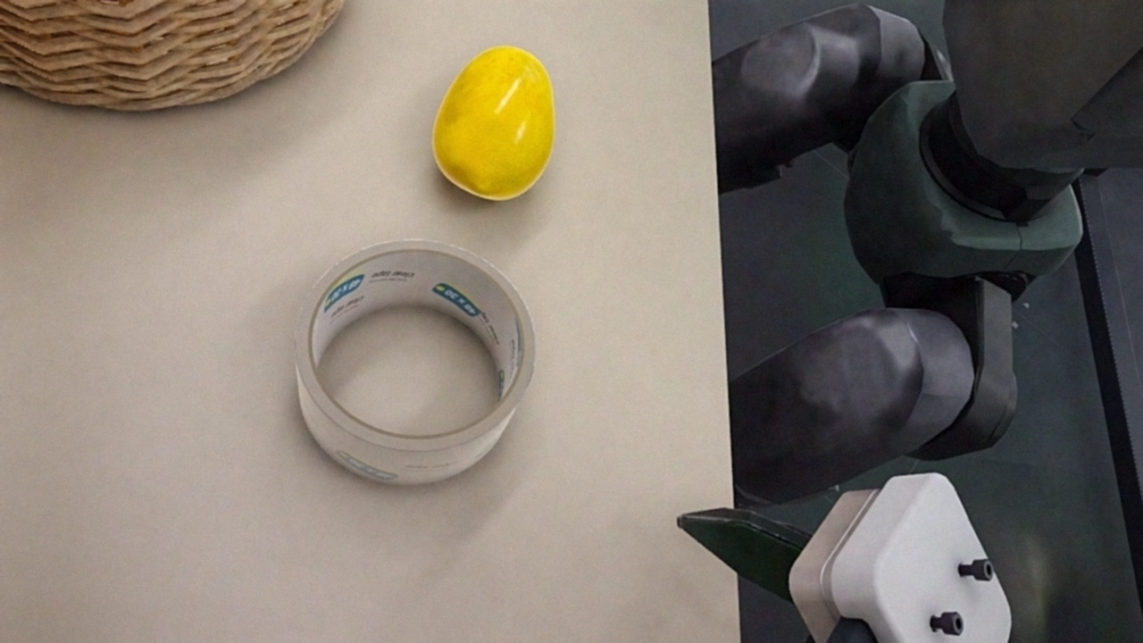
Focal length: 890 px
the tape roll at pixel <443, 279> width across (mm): 86
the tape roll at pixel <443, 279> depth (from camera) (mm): 361
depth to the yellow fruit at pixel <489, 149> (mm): 374
